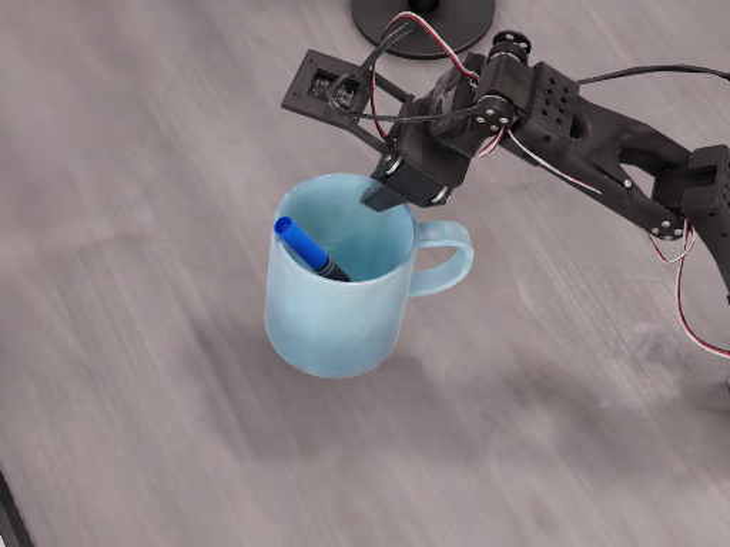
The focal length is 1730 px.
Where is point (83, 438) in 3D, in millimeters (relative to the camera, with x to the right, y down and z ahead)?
(-195, 114, 1200)

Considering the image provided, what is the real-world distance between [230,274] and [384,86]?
0.260 meters

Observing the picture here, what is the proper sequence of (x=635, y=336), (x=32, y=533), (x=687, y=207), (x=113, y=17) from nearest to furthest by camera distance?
(x=687, y=207) < (x=32, y=533) < (x=635, y=336) < (x=113, y=17)

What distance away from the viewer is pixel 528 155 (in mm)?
1021

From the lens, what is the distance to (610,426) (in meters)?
1.204

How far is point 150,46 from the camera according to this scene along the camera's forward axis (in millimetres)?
1409

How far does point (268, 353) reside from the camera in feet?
4.065

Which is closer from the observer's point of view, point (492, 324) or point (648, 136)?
point (648, 136)

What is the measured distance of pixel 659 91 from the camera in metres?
1.380

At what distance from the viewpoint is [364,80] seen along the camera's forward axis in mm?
1071

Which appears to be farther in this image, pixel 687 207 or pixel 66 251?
pixel 66 251

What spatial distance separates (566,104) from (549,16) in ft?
1.408

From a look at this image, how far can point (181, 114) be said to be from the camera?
136.8cm

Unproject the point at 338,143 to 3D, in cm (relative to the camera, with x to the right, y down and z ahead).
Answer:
(-2.1, -10.2, 135.1)

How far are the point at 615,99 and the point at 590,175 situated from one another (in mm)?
370

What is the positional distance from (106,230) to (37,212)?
56 millimetres

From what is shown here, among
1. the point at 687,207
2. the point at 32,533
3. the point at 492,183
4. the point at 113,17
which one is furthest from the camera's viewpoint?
the point at 113,17

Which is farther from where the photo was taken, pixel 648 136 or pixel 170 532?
pixel 170 532

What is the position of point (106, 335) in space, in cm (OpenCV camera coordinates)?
(-18.7, 4.5, 124.8)

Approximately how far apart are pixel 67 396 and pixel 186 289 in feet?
0.394

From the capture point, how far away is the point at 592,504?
1169 mm

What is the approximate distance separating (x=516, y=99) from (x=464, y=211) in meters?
0.316

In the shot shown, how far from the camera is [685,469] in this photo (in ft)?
3.888
